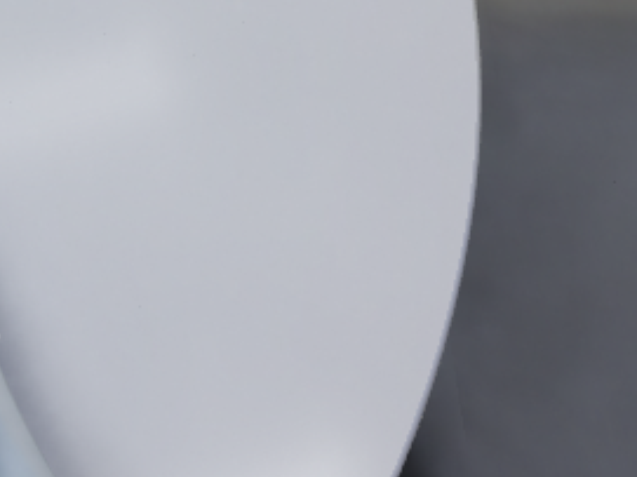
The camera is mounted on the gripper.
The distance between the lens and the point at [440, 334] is 385 mm.
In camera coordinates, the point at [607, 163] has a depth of 708 mm.
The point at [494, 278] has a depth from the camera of 654 mm.
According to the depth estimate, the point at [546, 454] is 610 mm from the camera.
